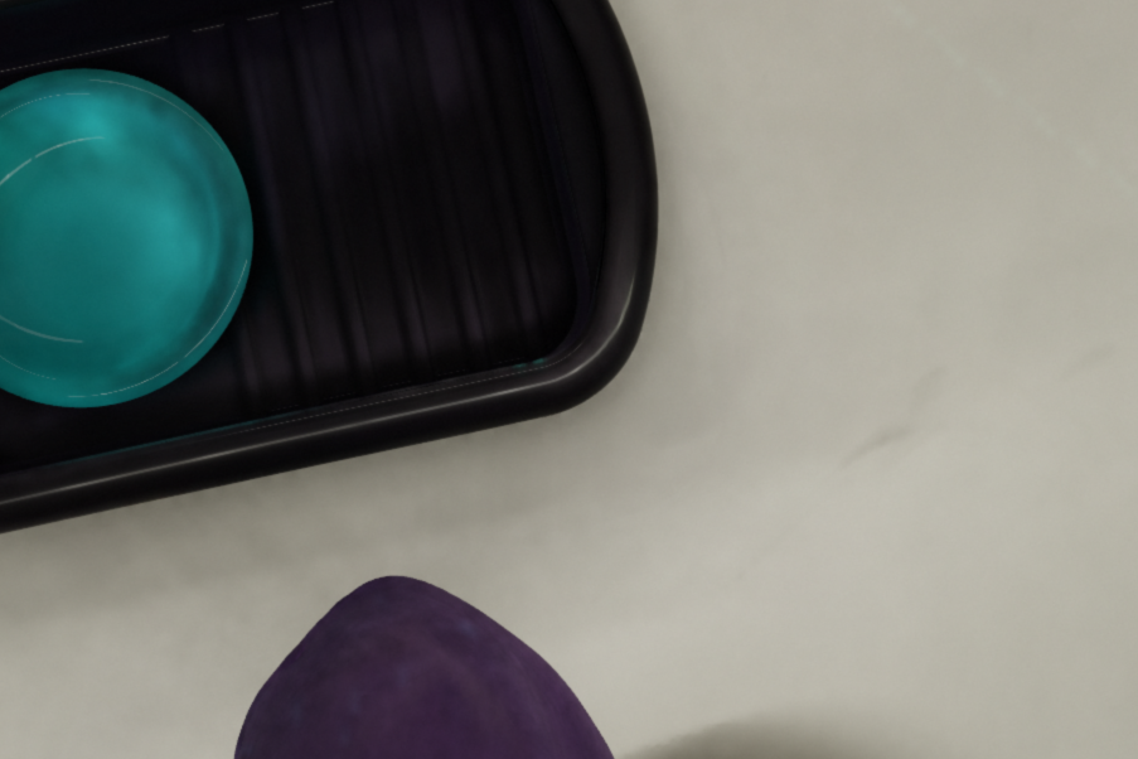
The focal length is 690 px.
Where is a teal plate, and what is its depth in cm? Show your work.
Pixel: (62, 179)
Edge pixels: (82, 68), (82, 407)
Span in the image = 407 - 68 = 339 px
True span ≈ 9.9 cm
Depth = focal length * true span / span in the image = 690 * 9.9 / 339 = 20.2 cm
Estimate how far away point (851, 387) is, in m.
0.21
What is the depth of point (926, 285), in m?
0.21
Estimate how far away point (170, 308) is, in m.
0.21
